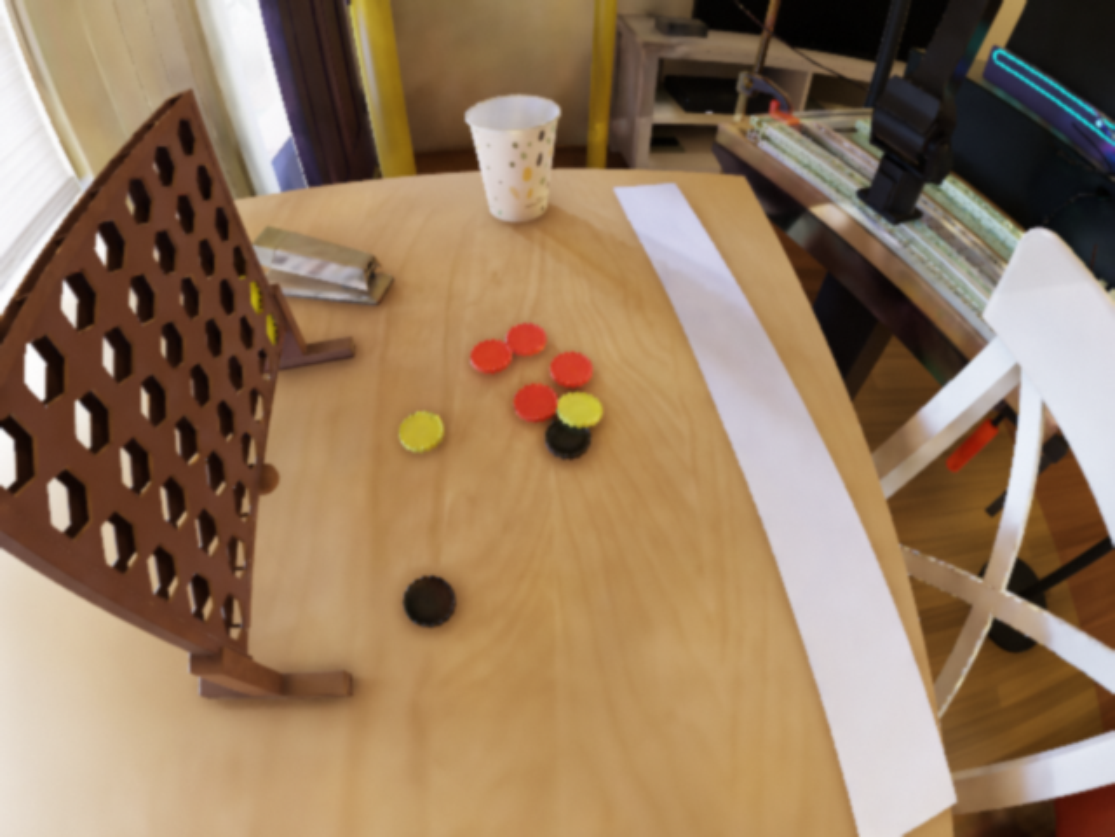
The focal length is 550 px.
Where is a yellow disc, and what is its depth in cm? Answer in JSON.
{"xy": [420, 433], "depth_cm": 38.1}
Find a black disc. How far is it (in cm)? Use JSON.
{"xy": [439, 605], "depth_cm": 30.9}
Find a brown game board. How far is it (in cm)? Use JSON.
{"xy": [185, 381], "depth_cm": 23.1}
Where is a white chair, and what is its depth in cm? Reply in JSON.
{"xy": [1061, 370], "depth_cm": 29.1}
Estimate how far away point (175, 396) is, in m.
0.220
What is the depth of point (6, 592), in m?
0.287
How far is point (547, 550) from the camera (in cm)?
33.6
